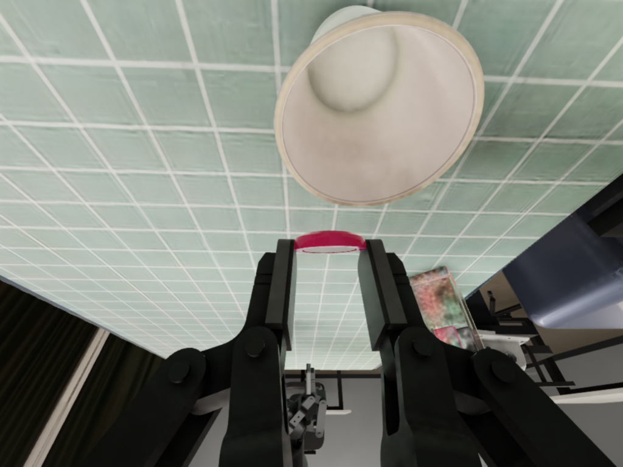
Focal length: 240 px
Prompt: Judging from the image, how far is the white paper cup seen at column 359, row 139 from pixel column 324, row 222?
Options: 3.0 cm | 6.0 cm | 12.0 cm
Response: 12.0 cm

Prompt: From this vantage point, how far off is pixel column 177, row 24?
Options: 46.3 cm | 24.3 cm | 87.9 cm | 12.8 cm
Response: 12.8 cm

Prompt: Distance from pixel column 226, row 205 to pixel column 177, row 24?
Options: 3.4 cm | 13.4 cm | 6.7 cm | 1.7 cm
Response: 13.4 cm

